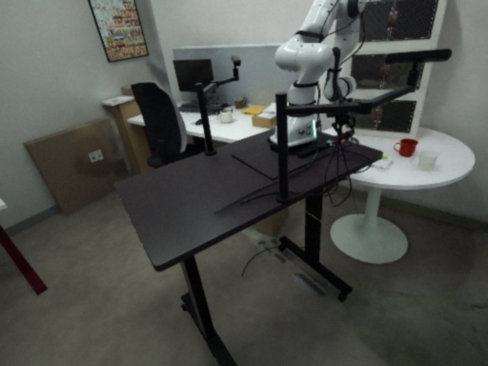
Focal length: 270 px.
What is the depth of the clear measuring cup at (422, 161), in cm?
141.8
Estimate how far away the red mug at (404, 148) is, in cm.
166.3
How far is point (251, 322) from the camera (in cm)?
158.8
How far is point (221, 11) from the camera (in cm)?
250.6
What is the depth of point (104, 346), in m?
1.555
